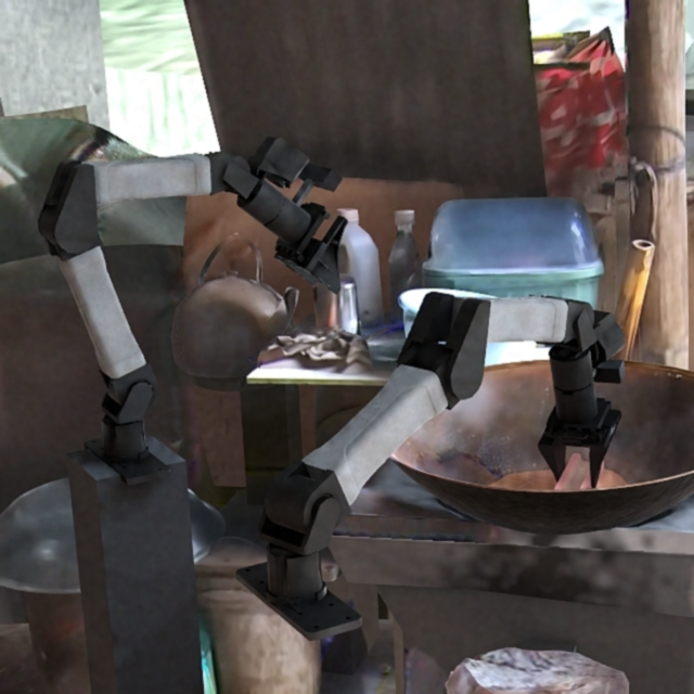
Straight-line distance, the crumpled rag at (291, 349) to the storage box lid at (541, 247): forty-nine centimetres.
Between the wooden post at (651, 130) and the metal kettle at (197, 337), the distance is ninety-four centimetres.
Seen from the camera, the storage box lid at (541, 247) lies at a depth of two hundred fifty-two centimetres.
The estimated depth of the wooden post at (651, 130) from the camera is two hundred forty-three centimetres.
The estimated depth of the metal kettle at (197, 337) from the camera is two hundred seventy centimetres.
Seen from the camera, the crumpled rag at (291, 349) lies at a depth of two hundred fifty-two centimetres.
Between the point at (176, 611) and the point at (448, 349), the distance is sixty-nine centimetres.
